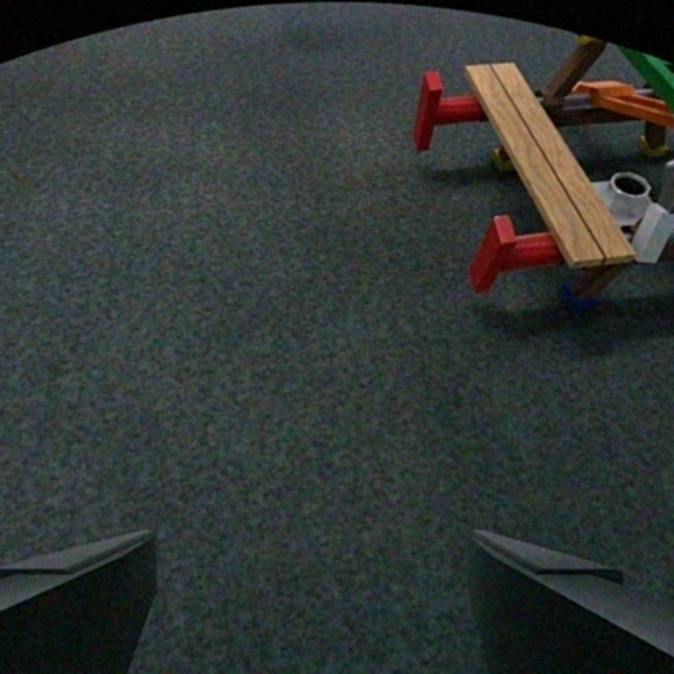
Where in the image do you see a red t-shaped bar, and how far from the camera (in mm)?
[457,111], 360 mm

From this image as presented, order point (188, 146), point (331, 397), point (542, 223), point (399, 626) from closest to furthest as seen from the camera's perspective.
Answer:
1. point (399, 626)
2. point (331, 397)
3. point (542, 223)
4. point (188, 146)

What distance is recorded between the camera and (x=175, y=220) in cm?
36.6

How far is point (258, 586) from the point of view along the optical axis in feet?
0.81

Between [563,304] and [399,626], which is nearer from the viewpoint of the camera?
[399,626]

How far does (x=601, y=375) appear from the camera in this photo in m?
0.31

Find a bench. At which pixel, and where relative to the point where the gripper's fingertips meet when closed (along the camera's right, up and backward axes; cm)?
(534,151), offset (10.8, 13.8, -22.0)

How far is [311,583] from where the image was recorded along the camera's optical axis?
24.8cm

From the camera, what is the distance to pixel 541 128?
1.095ft

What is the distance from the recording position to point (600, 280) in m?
0.32

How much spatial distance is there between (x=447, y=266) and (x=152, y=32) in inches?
13.06

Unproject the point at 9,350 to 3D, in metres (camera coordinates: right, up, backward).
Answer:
(-0.165, -0.007, -0.306)

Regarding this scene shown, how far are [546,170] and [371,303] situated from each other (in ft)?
0.37

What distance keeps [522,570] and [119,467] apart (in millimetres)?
232

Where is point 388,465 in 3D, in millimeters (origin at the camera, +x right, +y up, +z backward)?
(24, -59, -278)

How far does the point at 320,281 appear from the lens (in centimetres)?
34.1

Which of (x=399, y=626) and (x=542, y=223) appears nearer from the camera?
(x=399, y=626)

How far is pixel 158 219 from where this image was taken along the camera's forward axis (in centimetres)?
36.6

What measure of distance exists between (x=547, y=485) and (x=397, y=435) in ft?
0.23
